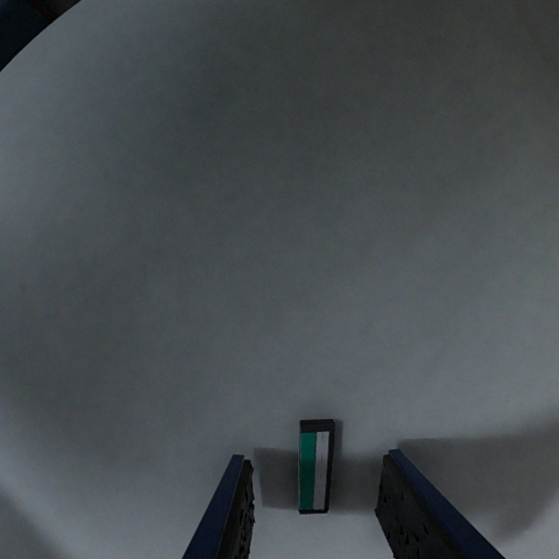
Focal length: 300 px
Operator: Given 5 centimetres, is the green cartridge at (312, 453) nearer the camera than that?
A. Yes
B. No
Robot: B
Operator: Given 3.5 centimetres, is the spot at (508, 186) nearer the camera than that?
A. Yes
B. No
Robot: B
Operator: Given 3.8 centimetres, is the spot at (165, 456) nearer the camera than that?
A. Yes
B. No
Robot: B
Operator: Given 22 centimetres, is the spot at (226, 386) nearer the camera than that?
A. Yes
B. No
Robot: A
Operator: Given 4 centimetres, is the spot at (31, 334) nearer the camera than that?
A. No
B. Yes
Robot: A
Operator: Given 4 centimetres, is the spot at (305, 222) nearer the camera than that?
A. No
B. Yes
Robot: A
